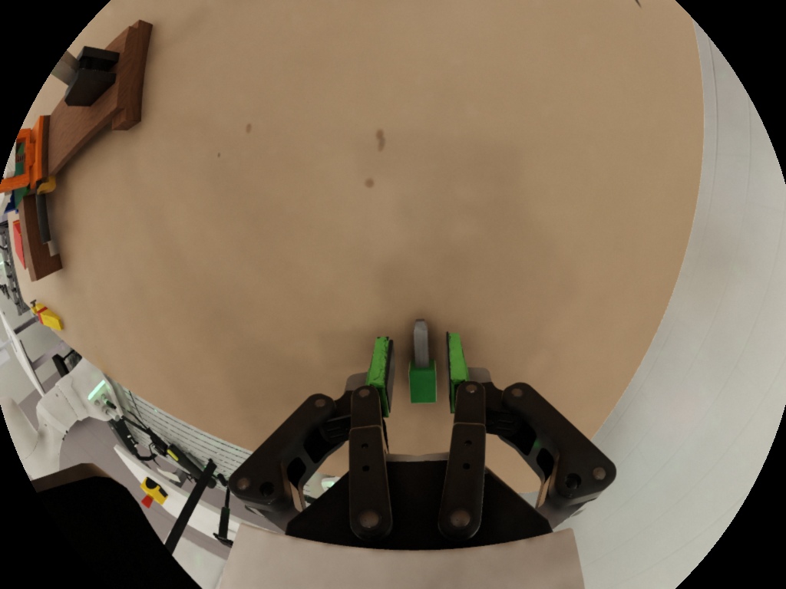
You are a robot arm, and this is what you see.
For the TCP to reach the spot at pixel 349,306, what translation is needed in the TCP frame?

left 1.6 in; up 0.8 in; forward 0.5 in

Find the gripper displacement, left-right and up-down in the camera view, that aligns it with the spot at pixel 360,81.

left 1.3 in; up 5.7 in

Q: how far are the fingertips from the spot at pixel 541,391?

4.0 in

Along the viewing direction, how far away is the spot at pixel 360,81?

4.5 in

